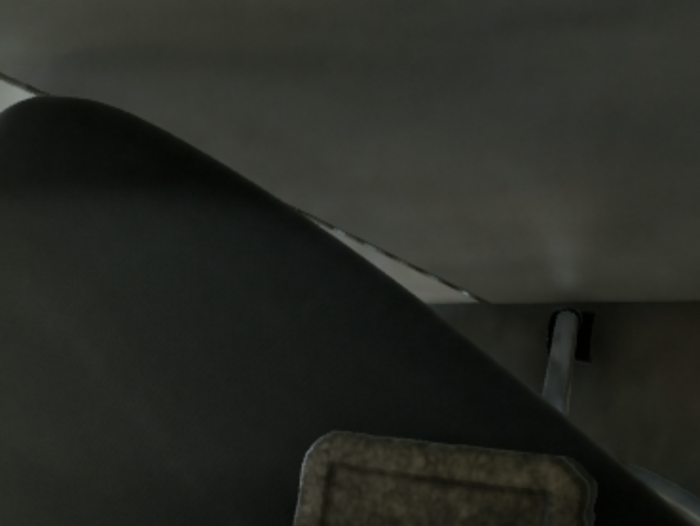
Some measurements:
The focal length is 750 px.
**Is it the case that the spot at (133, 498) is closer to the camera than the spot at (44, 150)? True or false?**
True.

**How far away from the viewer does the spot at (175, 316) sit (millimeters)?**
185

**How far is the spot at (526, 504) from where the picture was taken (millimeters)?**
111

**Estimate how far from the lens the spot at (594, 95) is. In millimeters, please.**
305

